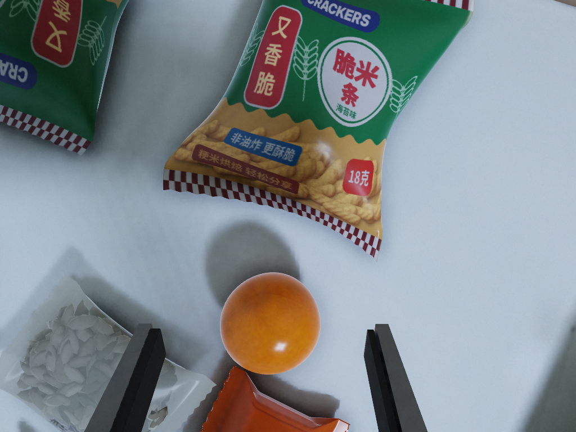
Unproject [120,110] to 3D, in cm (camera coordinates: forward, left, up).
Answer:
(21.6, 8.8, 5.6)

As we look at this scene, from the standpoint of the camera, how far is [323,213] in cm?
19.5

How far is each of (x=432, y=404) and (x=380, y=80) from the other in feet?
0.539

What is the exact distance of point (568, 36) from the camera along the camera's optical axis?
21.6cm

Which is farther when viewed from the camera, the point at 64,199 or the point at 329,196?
the point at 64,199

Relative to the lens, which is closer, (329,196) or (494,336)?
(329,196)

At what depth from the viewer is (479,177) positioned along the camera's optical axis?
214 millimetres

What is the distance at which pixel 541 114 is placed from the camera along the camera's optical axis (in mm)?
215

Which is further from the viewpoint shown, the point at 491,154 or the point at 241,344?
the point at 491,154

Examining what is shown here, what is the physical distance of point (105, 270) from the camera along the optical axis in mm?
214

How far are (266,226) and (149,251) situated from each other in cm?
6.3

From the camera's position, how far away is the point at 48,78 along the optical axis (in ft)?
0.609

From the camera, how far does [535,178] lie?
21.4 centimetres

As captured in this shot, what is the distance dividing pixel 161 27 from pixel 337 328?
18.4cm

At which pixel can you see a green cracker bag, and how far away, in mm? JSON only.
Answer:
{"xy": [311, 67], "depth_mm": 169}

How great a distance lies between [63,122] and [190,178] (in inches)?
2.78

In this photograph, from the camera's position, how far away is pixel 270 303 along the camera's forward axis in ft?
0.563

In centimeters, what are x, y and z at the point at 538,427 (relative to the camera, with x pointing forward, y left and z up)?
(21.1, -13.0, -11.0)

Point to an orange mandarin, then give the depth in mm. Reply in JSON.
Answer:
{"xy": [284, 314], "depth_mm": 170}
